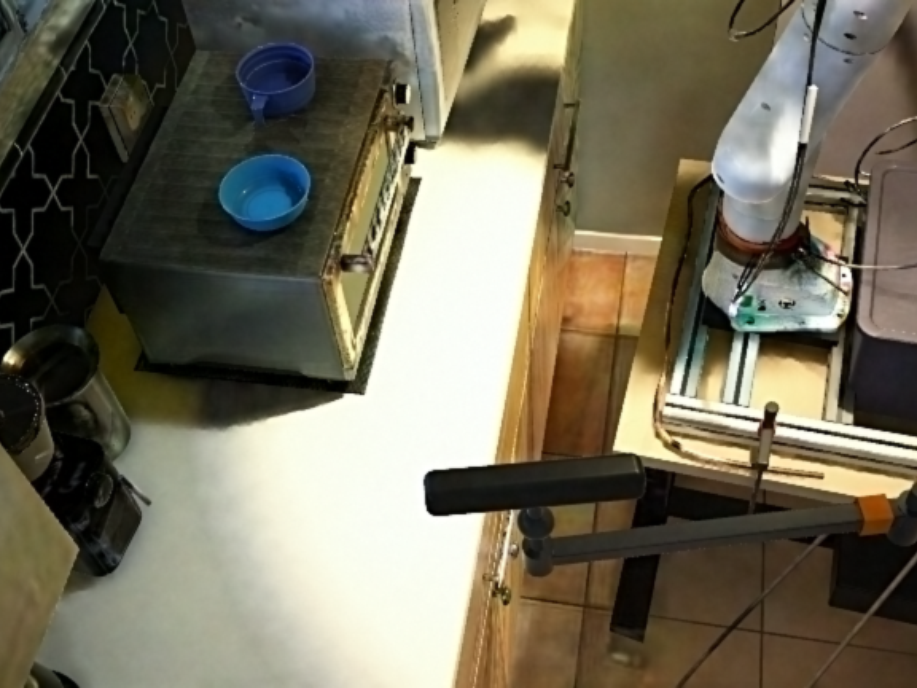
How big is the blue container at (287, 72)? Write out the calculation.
True span ≈ 10.7 cm
Edge pixels: (245, 94), (313, 64)
Apparent span = √((313 - 245)² + (94 - 64)²) = 74 px
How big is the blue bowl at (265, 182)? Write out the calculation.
True span ≈ 11.3 cm
Edge pixels: (219, 192), (308, 192)
Apparent span = 308 - 219 = 89 px
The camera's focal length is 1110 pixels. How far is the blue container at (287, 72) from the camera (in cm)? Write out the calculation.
Distance from the camera = focal length · true span / apparent span = 1110 · 10.7 / 74 = 160.5 cm
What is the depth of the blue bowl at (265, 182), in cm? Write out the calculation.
Distance from the camera = focal length · true span / apparent span = 1110 · 11.3 / 89 = 140.9 cm
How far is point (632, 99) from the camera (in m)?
2.499
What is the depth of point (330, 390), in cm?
157.9
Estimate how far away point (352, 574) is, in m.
1.407
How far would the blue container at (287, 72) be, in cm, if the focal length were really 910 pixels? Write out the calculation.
Distance from the camera = focal length · true span / apparent span = 910 · 10.7 / 74 = 131.6 cm
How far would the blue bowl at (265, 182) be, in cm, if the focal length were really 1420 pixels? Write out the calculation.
Distance from the camera = focal length · true span / apparent span = 1420 · 11.3 / 89 = 180.3 cm
